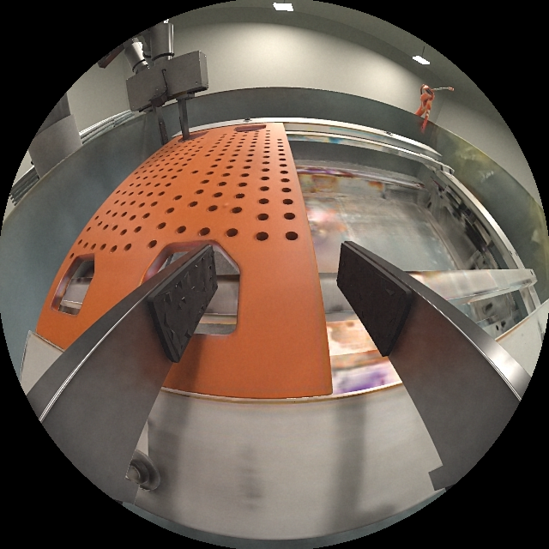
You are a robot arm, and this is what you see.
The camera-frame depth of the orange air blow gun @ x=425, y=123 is 34.7 centimetres.
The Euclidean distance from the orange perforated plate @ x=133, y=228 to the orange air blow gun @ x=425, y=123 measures 80.9 centimetres.
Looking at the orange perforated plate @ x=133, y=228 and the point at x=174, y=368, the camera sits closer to the point at x=174, y=368.
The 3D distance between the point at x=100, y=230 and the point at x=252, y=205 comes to 15.5 centimetres.
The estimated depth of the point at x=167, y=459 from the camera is 4.2 centimetres.
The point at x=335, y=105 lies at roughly 38.1 centimetres from the camera.
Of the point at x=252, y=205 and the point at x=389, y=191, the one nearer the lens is the point at x=252, y=205.
